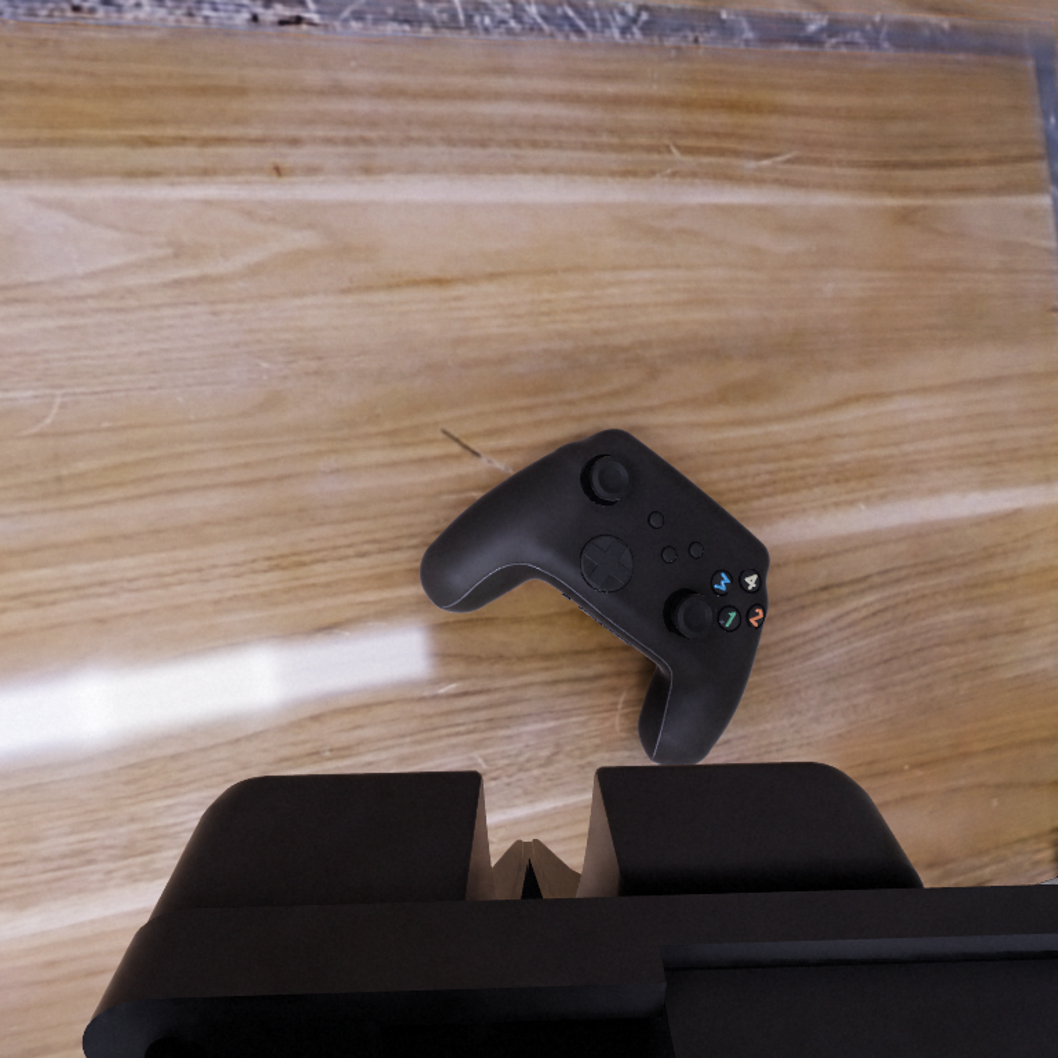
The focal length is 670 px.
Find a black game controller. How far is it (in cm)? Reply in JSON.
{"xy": [668, 568], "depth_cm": 27.9}
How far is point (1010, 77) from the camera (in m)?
0.40
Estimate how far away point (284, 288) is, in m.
0.29
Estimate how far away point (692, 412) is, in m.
0.34
